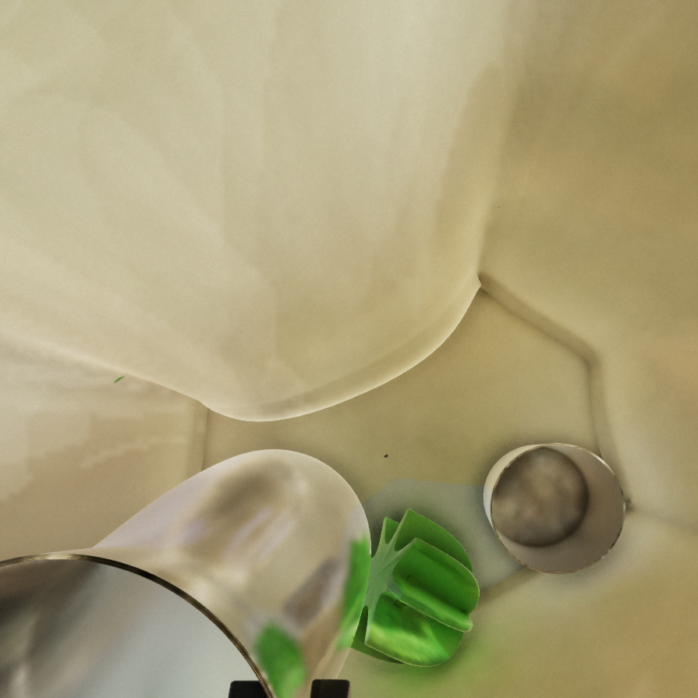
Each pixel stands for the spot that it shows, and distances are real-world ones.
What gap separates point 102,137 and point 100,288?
3.3 cm

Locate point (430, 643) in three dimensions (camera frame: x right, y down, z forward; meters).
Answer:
(0.033, 0.117, 0.211)

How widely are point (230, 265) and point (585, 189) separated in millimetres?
110

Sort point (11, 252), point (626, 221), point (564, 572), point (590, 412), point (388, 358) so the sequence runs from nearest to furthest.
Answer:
point (11, 252) → point (626, 221) → point (388, 358) → point (564, 572) → point (590, 412)

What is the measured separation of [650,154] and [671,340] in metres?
0.08

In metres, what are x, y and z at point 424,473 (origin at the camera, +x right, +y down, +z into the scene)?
(0.036, 0.059, 0.256)

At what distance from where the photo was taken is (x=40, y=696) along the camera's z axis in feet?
0.42

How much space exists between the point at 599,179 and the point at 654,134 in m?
0.03

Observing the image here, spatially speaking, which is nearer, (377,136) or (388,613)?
(377,136)

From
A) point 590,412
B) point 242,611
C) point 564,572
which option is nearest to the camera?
point 242,611

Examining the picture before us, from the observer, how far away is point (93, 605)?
16.2cm

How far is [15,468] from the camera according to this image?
15.6 centimetres

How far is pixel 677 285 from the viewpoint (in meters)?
0.16

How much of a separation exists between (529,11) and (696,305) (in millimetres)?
102

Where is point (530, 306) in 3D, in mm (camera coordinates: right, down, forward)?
(80, -18, 248)

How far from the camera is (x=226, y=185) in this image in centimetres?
7.2

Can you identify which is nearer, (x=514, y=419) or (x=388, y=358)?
(x=388, y=358)

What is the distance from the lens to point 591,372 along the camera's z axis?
251 millimetres

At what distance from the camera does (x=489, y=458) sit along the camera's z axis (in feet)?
0.83

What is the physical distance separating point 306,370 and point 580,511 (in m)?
0.16

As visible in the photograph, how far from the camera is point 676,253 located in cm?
15.1

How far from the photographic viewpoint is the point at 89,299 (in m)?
0.09

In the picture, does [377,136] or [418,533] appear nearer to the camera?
[377,136]
